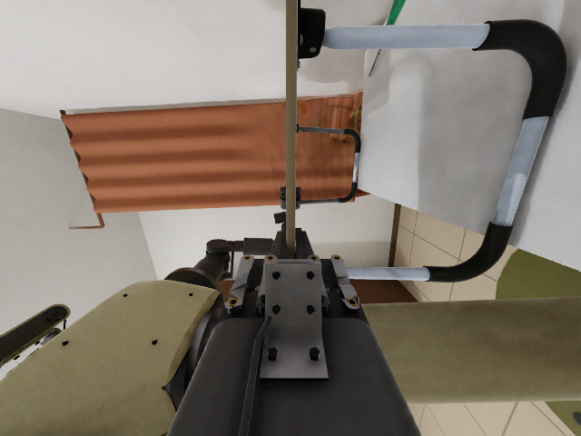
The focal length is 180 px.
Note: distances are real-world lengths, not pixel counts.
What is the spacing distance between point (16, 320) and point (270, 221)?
1.627 metres

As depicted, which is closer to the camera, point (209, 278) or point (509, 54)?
point (509, 54)

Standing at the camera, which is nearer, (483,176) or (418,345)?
(483,176)

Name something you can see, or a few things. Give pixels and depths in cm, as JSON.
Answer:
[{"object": "folding lap table", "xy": [544, 46], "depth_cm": 16.5}]

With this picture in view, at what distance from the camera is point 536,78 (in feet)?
0.586

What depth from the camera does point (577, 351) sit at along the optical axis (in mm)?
285

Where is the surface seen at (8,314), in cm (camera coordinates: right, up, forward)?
(-149.9, -51.4, 97.9)

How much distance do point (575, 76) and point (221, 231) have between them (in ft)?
6.498

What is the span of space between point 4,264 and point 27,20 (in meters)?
1.255

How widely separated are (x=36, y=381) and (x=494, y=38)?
645 millimetres

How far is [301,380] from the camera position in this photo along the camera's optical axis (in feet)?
0.237

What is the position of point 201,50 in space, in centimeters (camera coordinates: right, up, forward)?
(-28.1, 53.2, 58.5)

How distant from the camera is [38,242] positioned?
1105 millimetres

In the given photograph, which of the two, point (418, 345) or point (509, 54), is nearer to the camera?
point (509, 54)

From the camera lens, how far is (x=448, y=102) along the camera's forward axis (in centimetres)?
30.3

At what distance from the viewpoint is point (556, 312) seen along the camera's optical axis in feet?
1.071

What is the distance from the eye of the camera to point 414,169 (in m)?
0.394

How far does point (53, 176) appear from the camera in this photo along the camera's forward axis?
3.892 feet
